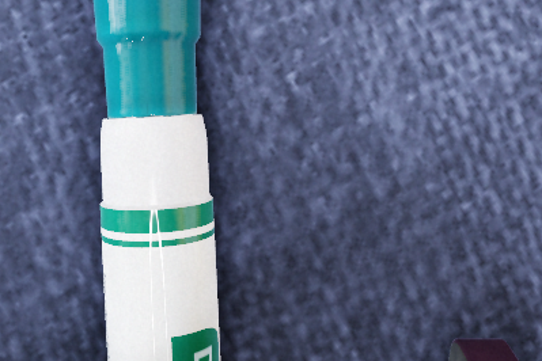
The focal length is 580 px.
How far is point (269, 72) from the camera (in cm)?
10.1
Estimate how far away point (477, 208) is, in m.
0.104
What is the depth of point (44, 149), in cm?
9.9
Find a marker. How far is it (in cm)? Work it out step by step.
Location: (152, 192)
Edge pixels: (104, 283), (215, 278)
Span in the image = sqrt((215 - 104)**2 + (283 - 278)**2) = 111 px
True span ~ 1.7 cm
Depth = focal length * true span / span in the image = 580 * 1.7 / 111 = 8.9 cm
